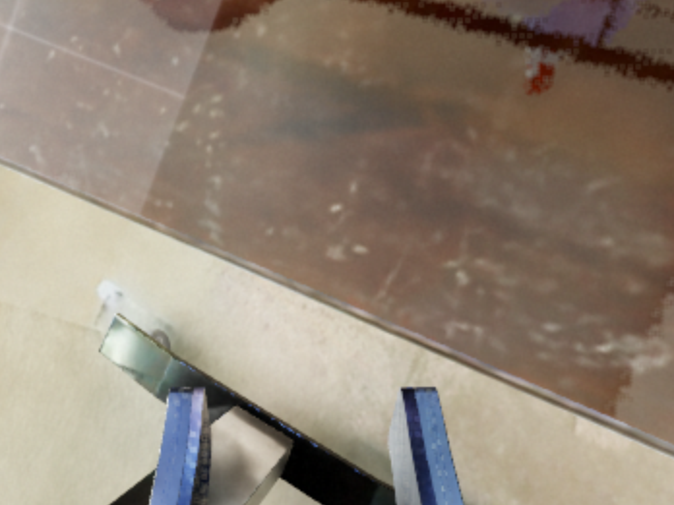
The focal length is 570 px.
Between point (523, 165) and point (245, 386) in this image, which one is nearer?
point (523, 165)

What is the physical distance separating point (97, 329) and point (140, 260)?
16.1 cm

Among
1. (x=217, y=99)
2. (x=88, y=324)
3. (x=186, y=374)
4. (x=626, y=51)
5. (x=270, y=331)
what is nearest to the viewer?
(x=626, y=51)

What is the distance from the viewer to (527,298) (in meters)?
0.134

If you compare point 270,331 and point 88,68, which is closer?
point 88,68

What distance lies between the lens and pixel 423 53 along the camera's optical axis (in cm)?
13.6

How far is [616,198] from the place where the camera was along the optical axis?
0.423 ft

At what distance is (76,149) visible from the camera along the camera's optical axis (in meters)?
0.158

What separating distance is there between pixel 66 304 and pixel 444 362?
0.702 m

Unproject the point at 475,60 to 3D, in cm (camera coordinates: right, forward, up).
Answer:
(3.2, 13.4, 4.4)

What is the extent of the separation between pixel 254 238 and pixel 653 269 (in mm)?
90

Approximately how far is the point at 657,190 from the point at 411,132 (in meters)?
0.053

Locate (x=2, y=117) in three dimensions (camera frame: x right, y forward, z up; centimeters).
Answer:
(-10.1, 16.4, 4.1)

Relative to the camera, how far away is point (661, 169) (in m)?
0.127

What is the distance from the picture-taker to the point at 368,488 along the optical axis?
0.810 meters

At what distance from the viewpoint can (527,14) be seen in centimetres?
13.1

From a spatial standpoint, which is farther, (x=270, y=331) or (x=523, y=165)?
(x=270, y=331)

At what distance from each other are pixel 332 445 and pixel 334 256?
2.884 feet

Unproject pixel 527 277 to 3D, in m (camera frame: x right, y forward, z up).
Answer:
(0.042, 0.134, -0.005)

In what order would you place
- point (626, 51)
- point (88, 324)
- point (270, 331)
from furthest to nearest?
point (88, 324)
point (270, 331)
point (626, 51)

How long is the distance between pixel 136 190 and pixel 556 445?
2.880ft

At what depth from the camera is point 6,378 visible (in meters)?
1.101

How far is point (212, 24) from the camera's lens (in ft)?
0.485
